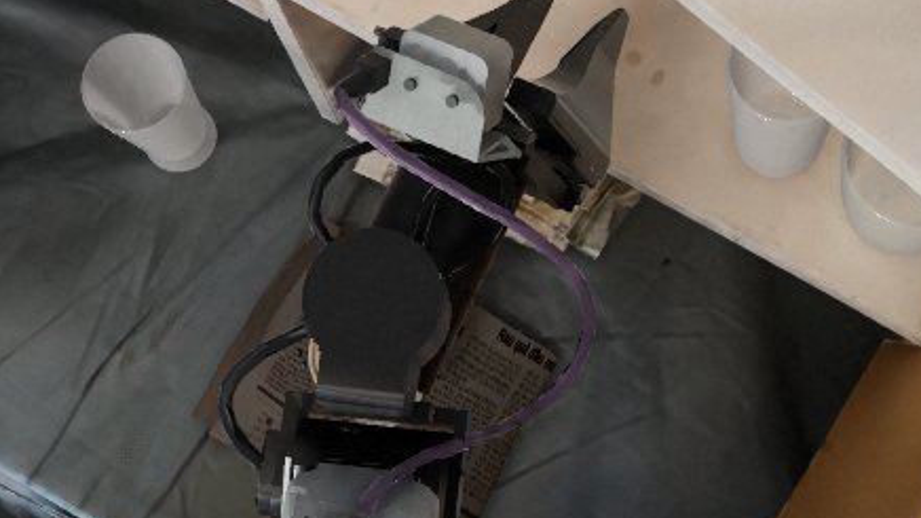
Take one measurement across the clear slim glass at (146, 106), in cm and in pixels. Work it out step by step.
True span ≈ 5.5 cm
Edges: (105, 128), (189, 84)
Span in pixels = √((189 − 105)² + (128 − 84)²) = 95 px
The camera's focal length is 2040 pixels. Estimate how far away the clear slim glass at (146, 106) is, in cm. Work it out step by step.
Depth = focal length × true span / span in pixels = 2040 × 5.5 / 95 = 118.1 cm
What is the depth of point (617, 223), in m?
1.340
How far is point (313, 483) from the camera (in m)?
0.836
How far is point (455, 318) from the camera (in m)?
0.903
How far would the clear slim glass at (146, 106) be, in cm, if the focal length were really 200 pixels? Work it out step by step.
Depth = focal length × true span / span in pixels = 200 × 5.5 / 95 = 11.6 cm
